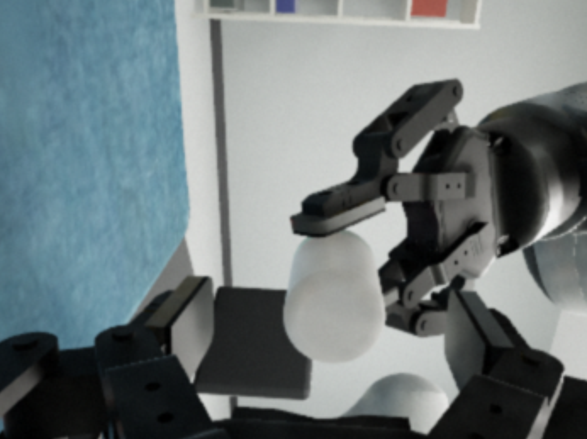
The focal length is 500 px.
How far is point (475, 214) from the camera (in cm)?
26.0
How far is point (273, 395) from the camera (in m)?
1.567
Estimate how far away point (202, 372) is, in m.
1.606
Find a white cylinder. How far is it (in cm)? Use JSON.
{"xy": [343, 290], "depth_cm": 15.7}
